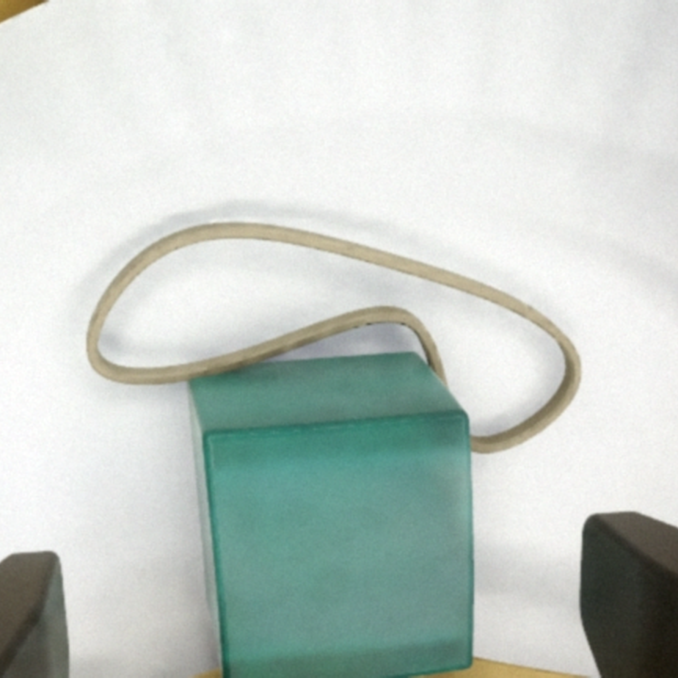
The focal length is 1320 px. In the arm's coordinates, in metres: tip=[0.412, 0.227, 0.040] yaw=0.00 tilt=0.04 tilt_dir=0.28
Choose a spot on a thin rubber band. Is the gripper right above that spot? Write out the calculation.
Thin rubber band: at (495, 443)
Going straight down, the gripper lands at: (242, 354)
Error right in the picture ≈ 0.032 m
Error up in the picture ≈ -0.014 m
Picture right, in the arm's axes = (cos(yaw), sin(yaw)) = (cos(0.00), sin(0.00)) = (1.000, 0.000)
Picture up, in the arm's axes = (-sin(yaw), cos(yaw)) = (0.000, 1.000)
Move = error right × picture right + error up × picture up = 0.032 × (1.000, 0.000) + (-0.014) × (0.000, 1.000) = (0.032, -0.014) m
Target = tip + move = (0.412, 0.227) + (0.032, -0.014) = (0.444, 0.213) m
Length of the move = √(0.032² + (-0.014)²) = 0.035 m
Lined up (within 0.02 m)? 0.035 ≥ 0.02, so no
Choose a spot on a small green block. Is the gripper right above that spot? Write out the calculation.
Small green block: at (344, 523)
Going straight down, the gripper lands at: (242, 354)
Error right in the picture ≈ 0.008 m
Error up in the picture ≈ -0.013 m
Picture right, in the arm's axes = (cos(yaw), sin(yaw)) = (cos(0.00), sin(0.00)) = (1.000, 0.000)
Picture up, in the arm's axes = (-sin(yaw), cos(yaw)) = (0.000, 1.000)
Move = error right × picture right + error up × picture up = 0.008 × (1.000, 0.000) + (-0.013) × (0.000, 1.000) = (0.008, -0.013) m
Target = tip + move = (0.412, 0.227) + (0.008, -0.013) = (0.420, 0.214) m
Length of the move = √(0.008² + (-0.013)²) = 0.015 m
Lined up (within 0.02 m)? 0.015 < 0.02, so yes
